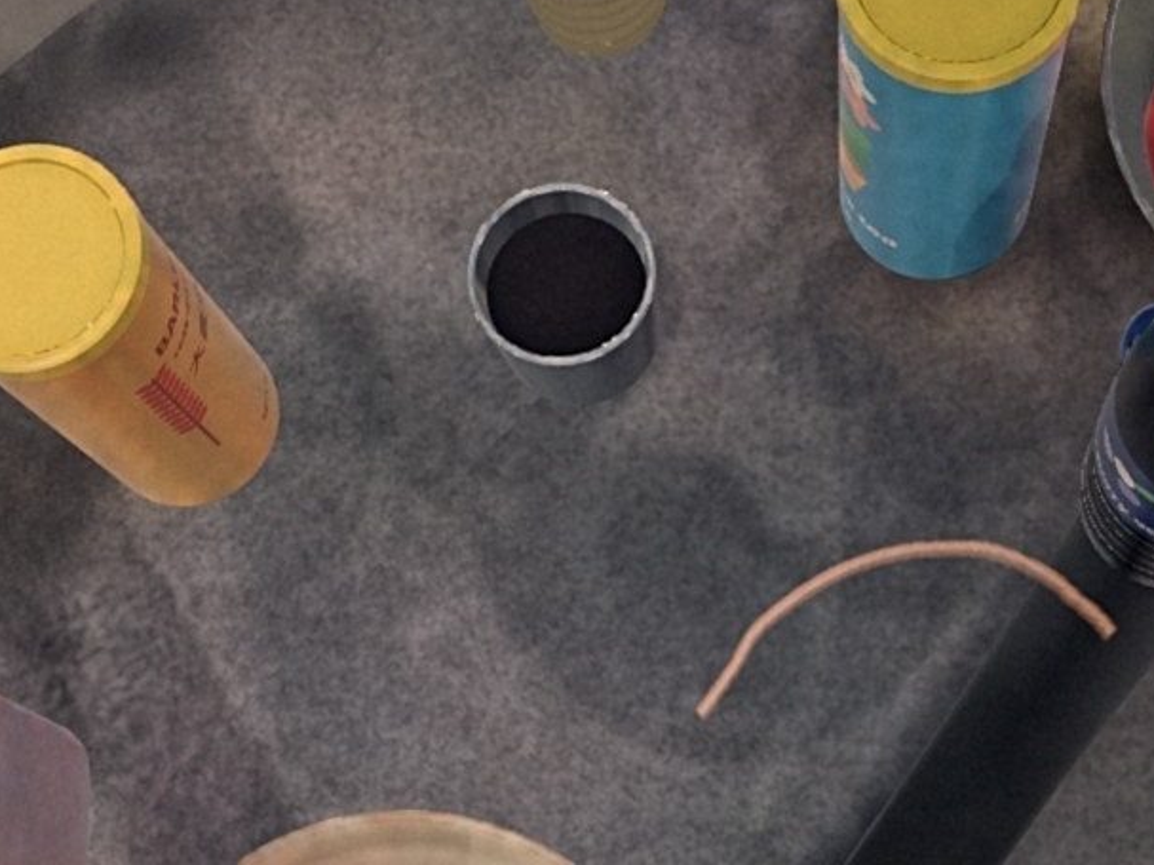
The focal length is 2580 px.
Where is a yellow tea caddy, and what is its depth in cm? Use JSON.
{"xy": [139, 364], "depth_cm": 76.1}
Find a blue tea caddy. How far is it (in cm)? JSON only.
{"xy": [924, 4], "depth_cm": 71.3}
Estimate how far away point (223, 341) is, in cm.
83.3
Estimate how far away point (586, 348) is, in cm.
85.3
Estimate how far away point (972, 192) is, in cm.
80.3
